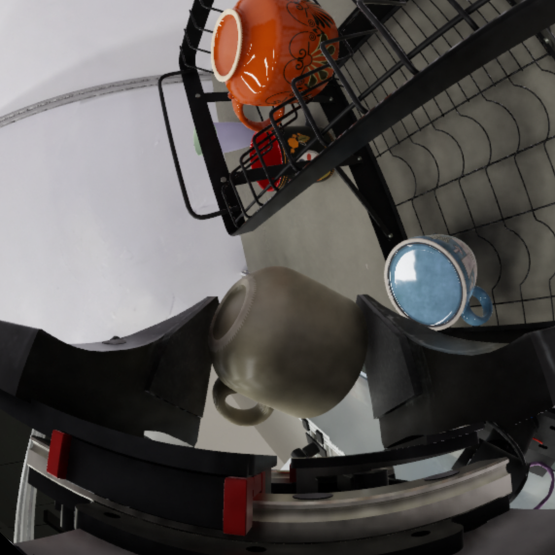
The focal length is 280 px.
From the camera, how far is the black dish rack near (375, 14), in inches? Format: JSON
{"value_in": 7.9}
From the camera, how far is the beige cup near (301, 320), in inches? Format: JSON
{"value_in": 4.0}
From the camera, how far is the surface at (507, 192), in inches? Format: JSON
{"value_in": 8.2}
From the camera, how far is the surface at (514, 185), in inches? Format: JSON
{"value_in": 7.8}
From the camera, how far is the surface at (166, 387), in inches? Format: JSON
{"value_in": 3.3}
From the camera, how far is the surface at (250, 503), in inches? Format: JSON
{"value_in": 1.0}
